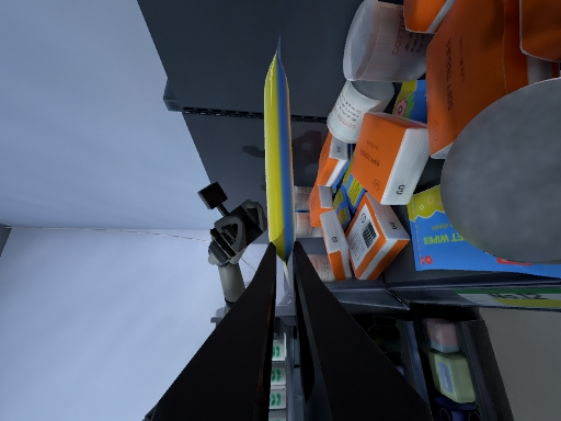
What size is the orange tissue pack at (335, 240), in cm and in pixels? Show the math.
Actual span ≈ 13.5 cm
Edges: (328, 211), (345, 279)
Span in pixels = √((345 − 328)² + (279 − 211)²) = 70 px
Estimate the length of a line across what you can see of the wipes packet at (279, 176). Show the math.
Actual span ≈ 11.4 cm
Edges: (274, 56), (283, 268)
Span in pixels = √((283 − 274)² + (268 − 56)²) = 212 px
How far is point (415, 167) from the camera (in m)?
0.231
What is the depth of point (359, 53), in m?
0.240
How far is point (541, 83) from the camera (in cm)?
8.5
